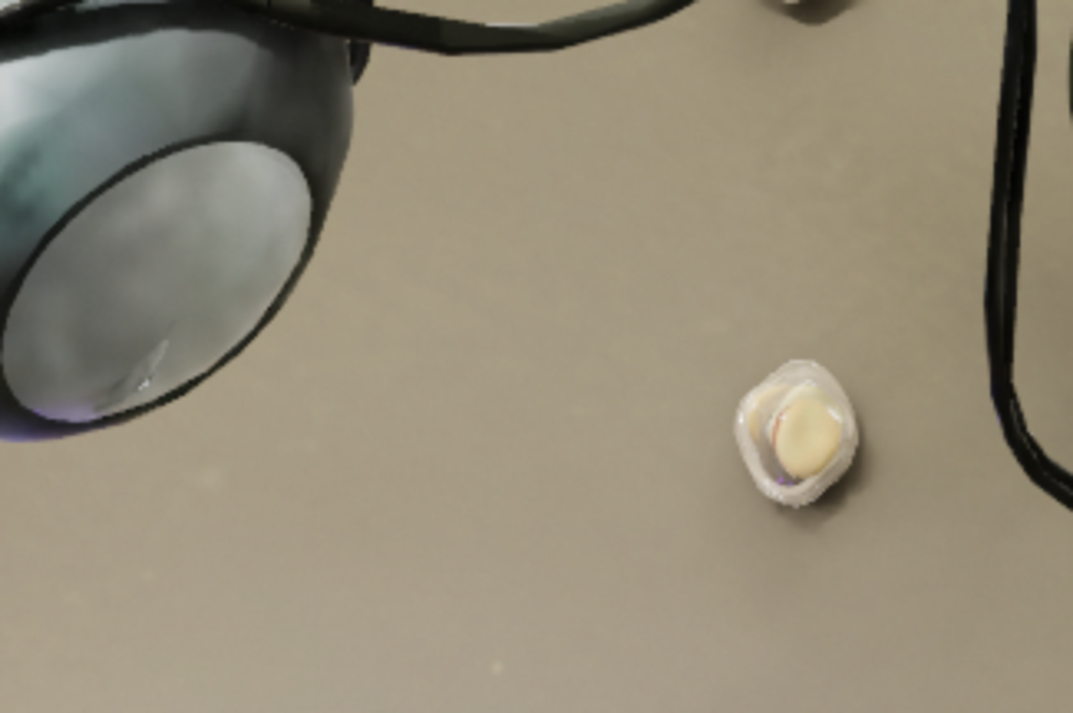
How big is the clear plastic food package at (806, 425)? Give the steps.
Actual size ≈ 3.9 cm
Edges: (749, 470), (845, 396)
Size in the image = √((845 − 749)² + (470 − 396)²) = 121 px
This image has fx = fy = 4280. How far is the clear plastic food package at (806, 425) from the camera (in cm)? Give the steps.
Distance = focal length × actual size / size in the image = 4280 × 3.9 / 121 = 138.0 cm
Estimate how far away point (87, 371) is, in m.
0.798
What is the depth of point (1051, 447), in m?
1.404
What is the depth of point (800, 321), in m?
1.432
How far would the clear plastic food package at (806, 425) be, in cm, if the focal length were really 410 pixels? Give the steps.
Distance = focal length × actual size / size in the image = 410 × 3.9 / 121 = 13.2 cm
